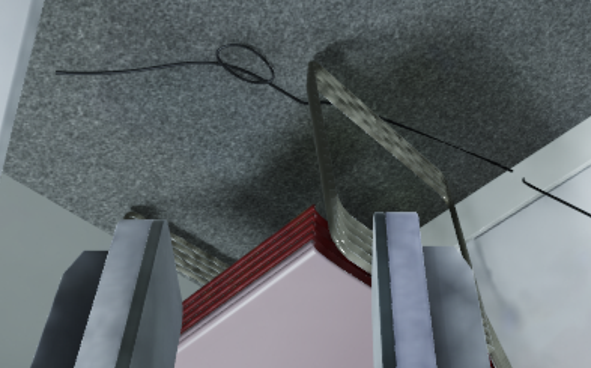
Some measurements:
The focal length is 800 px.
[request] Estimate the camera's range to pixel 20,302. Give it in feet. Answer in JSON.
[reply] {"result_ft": 6.2}
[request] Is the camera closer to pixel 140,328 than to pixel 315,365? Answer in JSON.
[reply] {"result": true}
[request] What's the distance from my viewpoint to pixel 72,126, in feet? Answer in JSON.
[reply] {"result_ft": 5.2}
